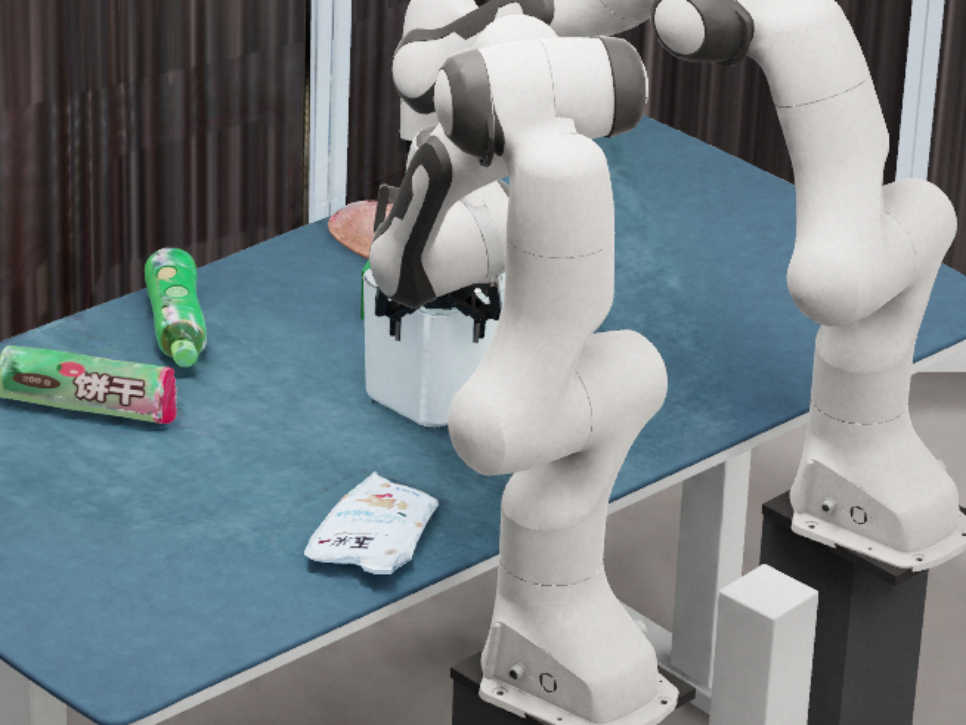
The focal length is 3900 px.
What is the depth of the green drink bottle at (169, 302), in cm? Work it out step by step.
Real size ≈ 5.7 cm
Edges: (152, 305), (197, 298)
Size in pixels = √((197 - 152)² + (305 - 298)²) = 46 px
Distance from the camera = focal length · real size / size in pixels = 3900 · 5.7 / 46 = 483.3 cm
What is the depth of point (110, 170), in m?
5.040
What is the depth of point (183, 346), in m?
4.728
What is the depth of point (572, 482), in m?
4.076
